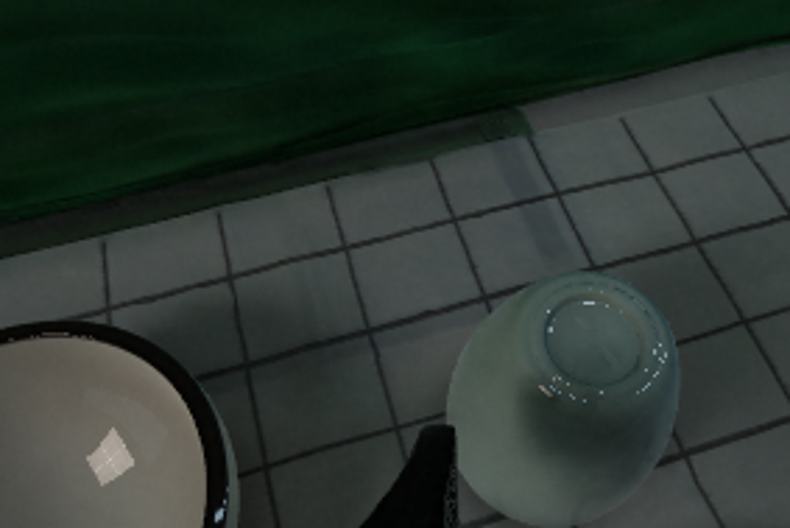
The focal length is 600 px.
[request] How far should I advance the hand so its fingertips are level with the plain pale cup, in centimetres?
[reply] 2.2
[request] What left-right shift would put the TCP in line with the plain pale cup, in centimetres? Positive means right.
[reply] -1.9
